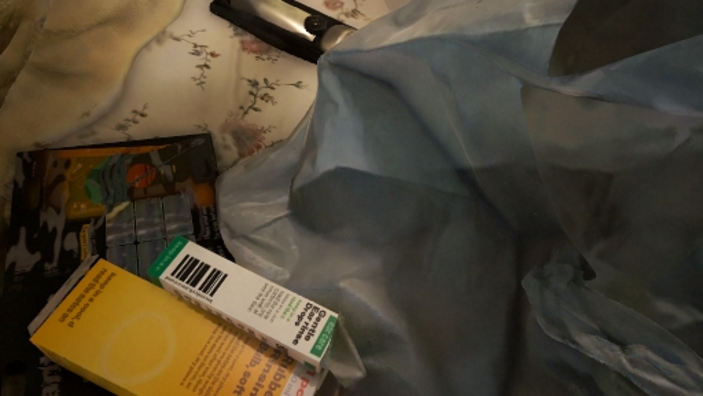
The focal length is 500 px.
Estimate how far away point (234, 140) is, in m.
0.390
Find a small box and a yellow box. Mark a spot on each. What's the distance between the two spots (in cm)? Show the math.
Small box: pixel (262, 311), depth ≈ 24.0 cm
Yellow box: pixel (105, 311), depth ≈ 23.9 cm
Offset across the image ≈ 7.6 cm
Depth offset = 24.0 − 23.9 = 0.1 cm
Distance = √(offset across the image² + depth offset²) = √(7.6² + 0.1²) = 7.6 cm
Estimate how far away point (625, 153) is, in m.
0.246
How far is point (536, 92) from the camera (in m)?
0.293
